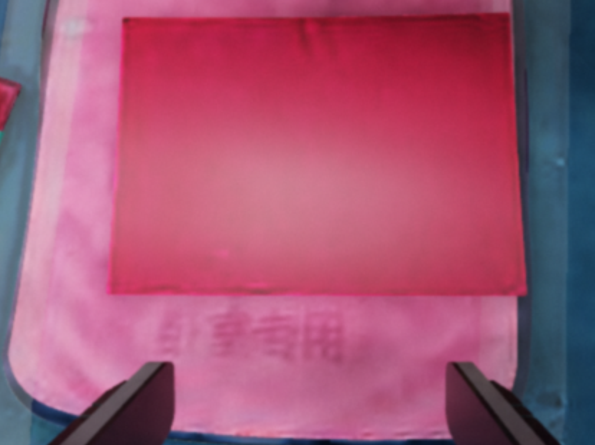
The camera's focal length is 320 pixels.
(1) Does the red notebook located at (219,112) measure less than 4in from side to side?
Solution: No.
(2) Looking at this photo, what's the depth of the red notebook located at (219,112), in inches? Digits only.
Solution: 6.9
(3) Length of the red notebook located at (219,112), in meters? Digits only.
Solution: 0.220
